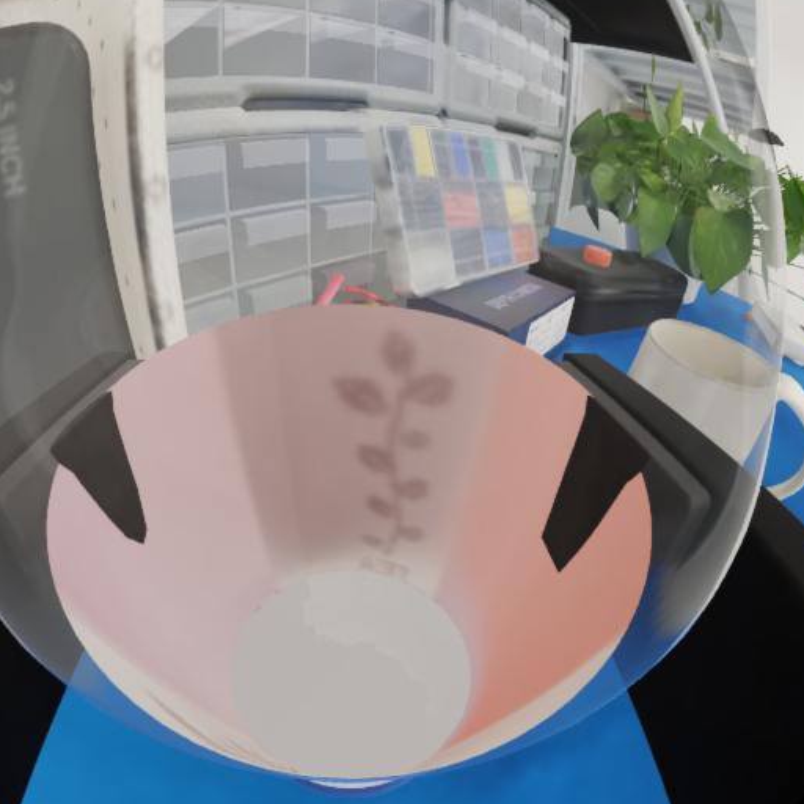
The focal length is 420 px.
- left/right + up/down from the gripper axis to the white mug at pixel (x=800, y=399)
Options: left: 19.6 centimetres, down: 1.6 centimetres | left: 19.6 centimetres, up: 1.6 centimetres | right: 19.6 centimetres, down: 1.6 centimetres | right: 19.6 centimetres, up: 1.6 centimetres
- right: 19.6 centimetres, down: 1.6 centimetres
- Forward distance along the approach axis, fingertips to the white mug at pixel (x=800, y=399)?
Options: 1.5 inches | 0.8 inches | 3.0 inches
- 1.5 inches
